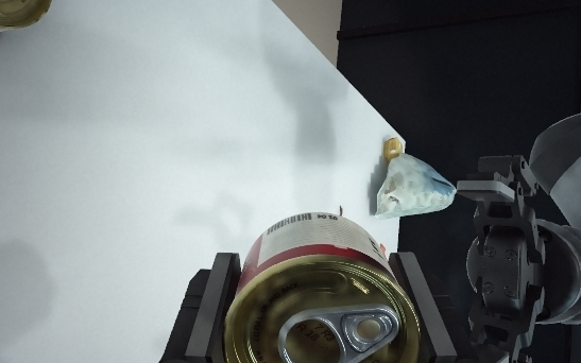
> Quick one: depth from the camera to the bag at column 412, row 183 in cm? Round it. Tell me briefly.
Around 83 cm.
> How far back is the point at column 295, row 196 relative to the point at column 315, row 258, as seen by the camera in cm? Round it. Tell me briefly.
About 41 cm further away.
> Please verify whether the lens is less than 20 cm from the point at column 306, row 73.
no
